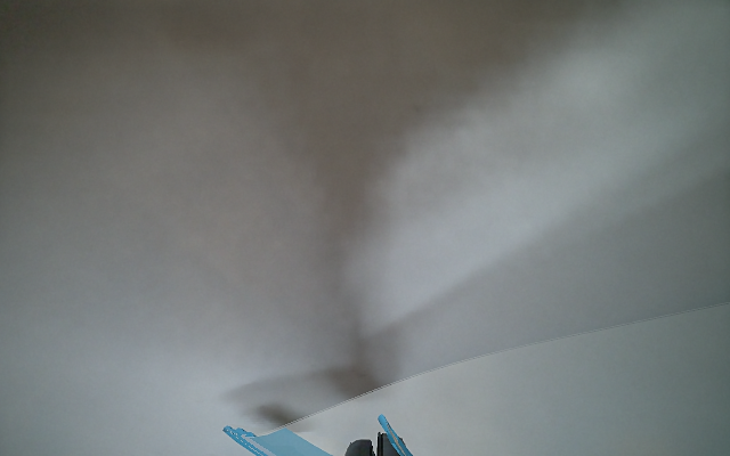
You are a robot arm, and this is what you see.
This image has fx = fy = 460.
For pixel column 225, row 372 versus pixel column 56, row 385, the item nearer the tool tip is pixel column 225, row 372.
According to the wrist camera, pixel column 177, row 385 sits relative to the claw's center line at 1.1 cm up.
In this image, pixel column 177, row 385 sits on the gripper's left.
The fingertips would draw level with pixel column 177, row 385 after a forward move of 0.8 cm.
